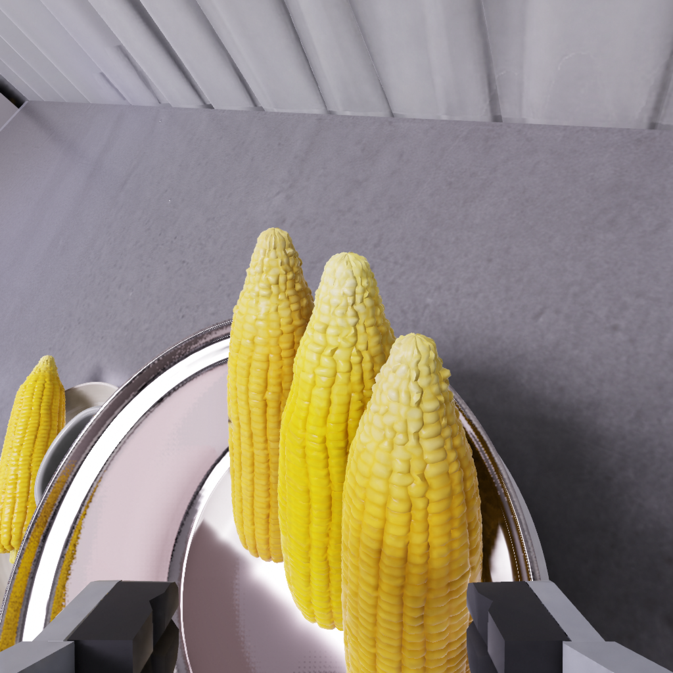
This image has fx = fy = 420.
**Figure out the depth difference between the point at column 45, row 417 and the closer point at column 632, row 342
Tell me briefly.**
The point at column 45, row 417 sits 4.6 in further back.

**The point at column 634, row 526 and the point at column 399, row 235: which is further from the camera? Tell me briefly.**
It's the point at column 399, row 235.

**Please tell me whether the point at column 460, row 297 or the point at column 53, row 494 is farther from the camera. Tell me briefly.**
My answer is the point at column 460, row 297.

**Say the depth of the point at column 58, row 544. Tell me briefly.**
I'd say 8.6 in.

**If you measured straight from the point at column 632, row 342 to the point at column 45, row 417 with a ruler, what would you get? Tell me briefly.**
Somewhere around 19.1 in.

